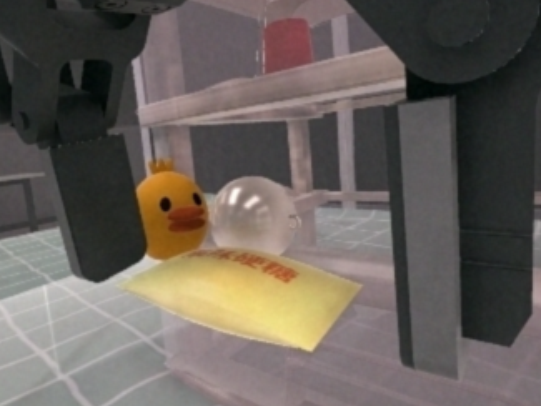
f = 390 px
I'd like the distance from the camera to point <137, 230>. Give it in cm.
10.9

What is the direct line distance between point <370, 79> and the translucent sphere at <235, 205>? Give it in cm.
5.1

Is it point <208, 290> or the translucent sphere at <235, 205> that's closer to the camera?
point <208, 290>

Between point <143, 183> and point <137, 230>, how far is it? Give it in cm.
3.4

Looking at this photo, what's the depth of point <478, 212>? Give it in cm.
5.0

So how far away from us is point <370, 79> in this picture? Give it in cm.
10.5

How far away does point <333, 268> sit from the point where this was shot? Give it in cm.
12.5

